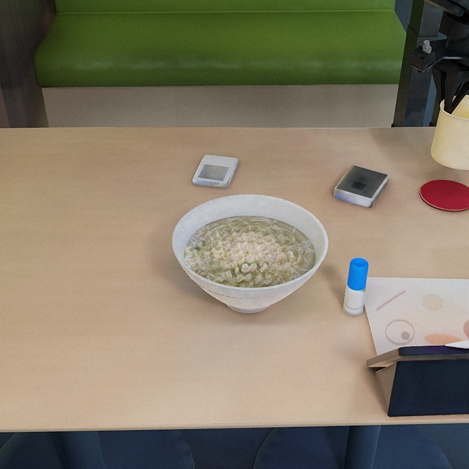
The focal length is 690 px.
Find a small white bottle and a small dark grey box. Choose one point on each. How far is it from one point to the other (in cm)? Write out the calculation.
Small white bottle: pixel (351, 308), depth ≈ 93.0 cm
Small dark grey box: pixel (357, 188), depth ≈ 115.7 cm
Gap in the image plane ≈ 18.5 cm
Depth gap = 115.7 - 93.0 = 22.7 cm
Total distance = √(gap in the image plane² + depth gap²) = √(18.5² + 22.7²) = 29.3 cm
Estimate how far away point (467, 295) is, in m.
0.96
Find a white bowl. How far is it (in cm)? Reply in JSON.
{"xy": [235, 263], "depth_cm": 89.9}
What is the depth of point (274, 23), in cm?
263.4
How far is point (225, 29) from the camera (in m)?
2.58
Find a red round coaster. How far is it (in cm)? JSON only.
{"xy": [430, 193], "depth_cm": 116.9}
